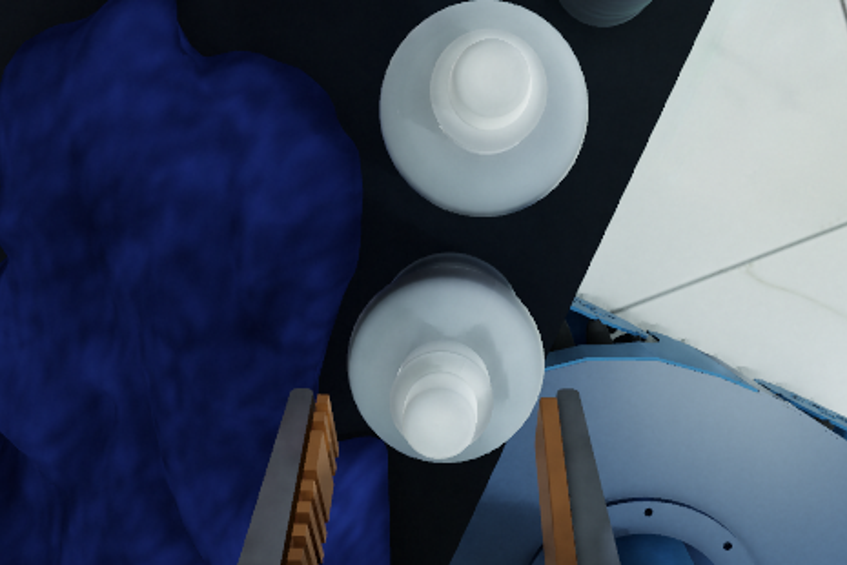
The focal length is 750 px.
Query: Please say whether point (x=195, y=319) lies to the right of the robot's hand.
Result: No
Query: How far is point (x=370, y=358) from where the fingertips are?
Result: roughly 2.8 centimetres
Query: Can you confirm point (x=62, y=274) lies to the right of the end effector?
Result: No
